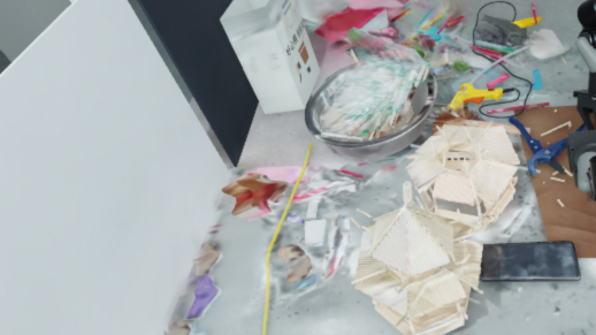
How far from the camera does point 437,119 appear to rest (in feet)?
4.212

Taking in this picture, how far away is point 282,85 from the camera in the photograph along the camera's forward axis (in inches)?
57.92

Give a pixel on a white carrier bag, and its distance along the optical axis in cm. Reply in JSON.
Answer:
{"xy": [276, 33], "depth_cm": 136.0}

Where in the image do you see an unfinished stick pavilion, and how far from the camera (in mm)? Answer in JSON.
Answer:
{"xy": [490, 188], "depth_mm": 986}

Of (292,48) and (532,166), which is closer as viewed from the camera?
(532,166)

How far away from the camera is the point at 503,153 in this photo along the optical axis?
40.42 inches

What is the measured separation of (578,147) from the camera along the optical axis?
3.103 ft

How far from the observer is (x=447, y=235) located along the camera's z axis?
2.815ft

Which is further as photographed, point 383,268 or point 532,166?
point 532,166

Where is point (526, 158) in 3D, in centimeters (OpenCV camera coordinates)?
(50.4, -2.2, 113.7)

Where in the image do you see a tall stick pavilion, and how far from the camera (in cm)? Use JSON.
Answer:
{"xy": [432, 258], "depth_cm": 83.3}

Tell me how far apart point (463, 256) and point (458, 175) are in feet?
0.598

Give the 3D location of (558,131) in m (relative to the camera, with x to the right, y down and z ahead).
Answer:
(0.587, -0.082, 1.157)

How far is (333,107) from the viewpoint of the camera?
1.376 meters

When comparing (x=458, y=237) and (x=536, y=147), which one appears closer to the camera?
(x=458, y=237)

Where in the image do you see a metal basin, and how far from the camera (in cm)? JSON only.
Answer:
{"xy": [327, 90], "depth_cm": 139.9}

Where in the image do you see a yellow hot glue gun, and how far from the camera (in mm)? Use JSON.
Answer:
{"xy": [475, 97], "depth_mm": 1295}

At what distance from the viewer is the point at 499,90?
127.6 cm

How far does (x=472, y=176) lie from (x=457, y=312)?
0.256 m

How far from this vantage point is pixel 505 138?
105.4 cm

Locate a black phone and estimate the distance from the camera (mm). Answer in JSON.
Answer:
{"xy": [547, 256], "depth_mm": 962}

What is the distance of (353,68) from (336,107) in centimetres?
12.9

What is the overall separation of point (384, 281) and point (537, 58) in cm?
78.2
